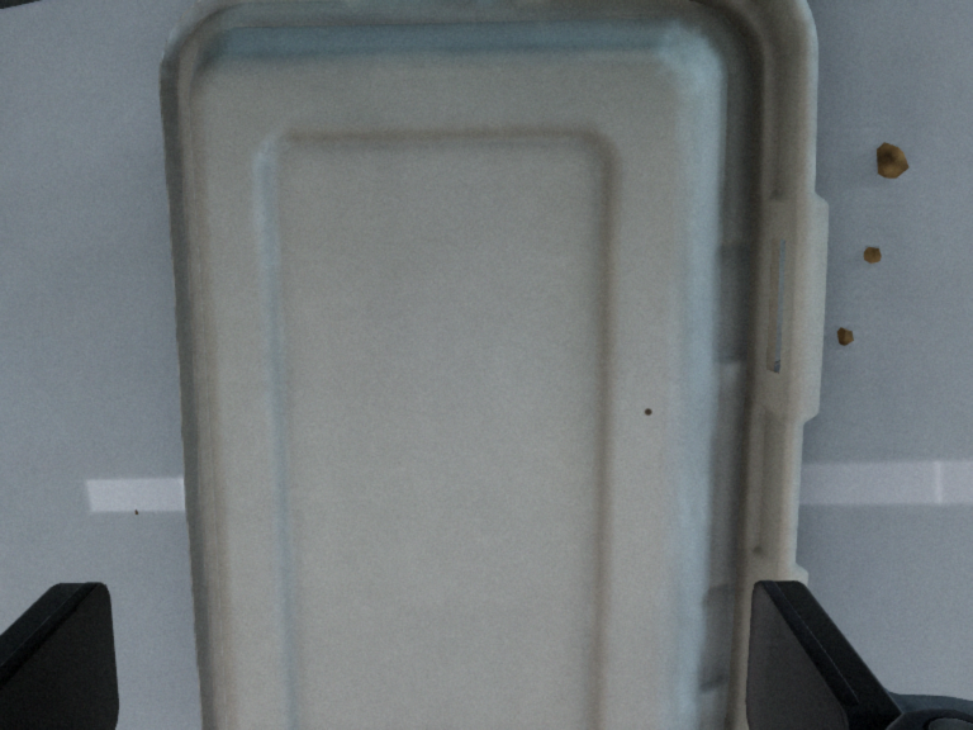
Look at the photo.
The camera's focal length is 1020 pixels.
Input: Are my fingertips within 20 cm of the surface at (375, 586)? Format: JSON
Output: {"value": true}
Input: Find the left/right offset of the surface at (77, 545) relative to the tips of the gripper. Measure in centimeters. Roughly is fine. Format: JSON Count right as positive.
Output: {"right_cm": -14}
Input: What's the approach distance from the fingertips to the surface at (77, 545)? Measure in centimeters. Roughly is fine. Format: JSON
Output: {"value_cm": 20}
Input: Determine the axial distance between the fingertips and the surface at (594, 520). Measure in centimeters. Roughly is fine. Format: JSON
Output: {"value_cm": 7}
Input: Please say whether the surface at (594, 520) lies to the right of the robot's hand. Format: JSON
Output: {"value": true}
